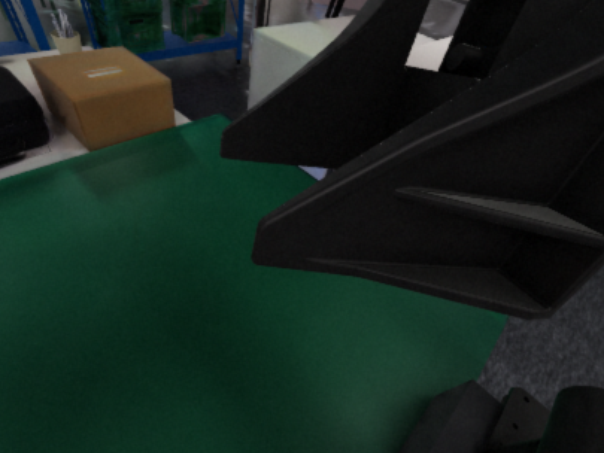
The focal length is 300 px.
Guess how far point (437, 413) is from the lens. (Unit: inches)
Answer:
Its depth is about 14.5 inches.
What depth would a depth sensor at the camera report for the brown cardboard box near (100, 79), in inches?
Answer:
Its depth is about 24.1 inches.
what's the real distance point (591, 429) to point (482, 423)
(Unit: inches)
Answer:
Somewhere around 5.5 inches.
Guess how far point (460, 274) is from the lens. (Unit: inches)
Answer:
Depth: 3.5 inches.
Could you figure out which of point (421, 70) and point (482, 423) is farther away?
Answer:
Point (482, 423), I'd say.
Can you tell if point (591, 429) is closer to the camera than point (281, 161)? Yes or no?
Answer:
No
